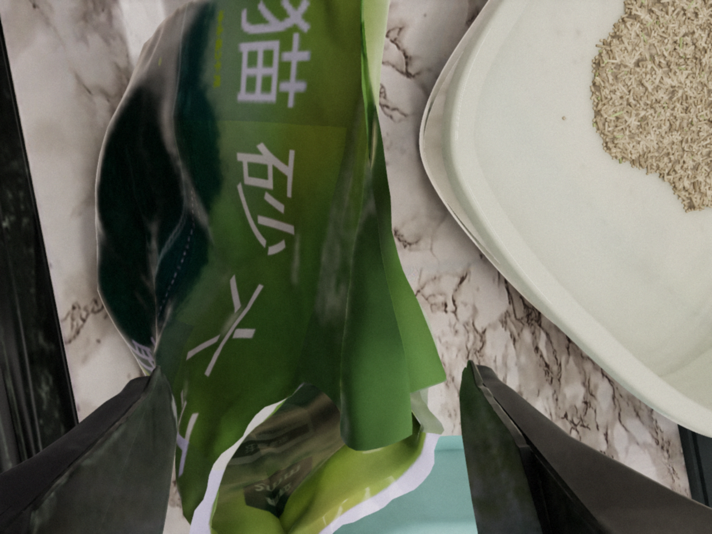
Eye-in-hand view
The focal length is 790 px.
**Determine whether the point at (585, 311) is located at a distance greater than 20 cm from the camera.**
yep

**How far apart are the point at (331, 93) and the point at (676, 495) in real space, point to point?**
17.3 cm

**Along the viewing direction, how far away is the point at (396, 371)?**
16.8 cm

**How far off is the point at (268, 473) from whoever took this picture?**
31.3 cm

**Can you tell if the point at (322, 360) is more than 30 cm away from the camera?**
nope

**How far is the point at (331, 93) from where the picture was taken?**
23.4 cm

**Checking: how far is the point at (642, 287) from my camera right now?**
56.0 cm

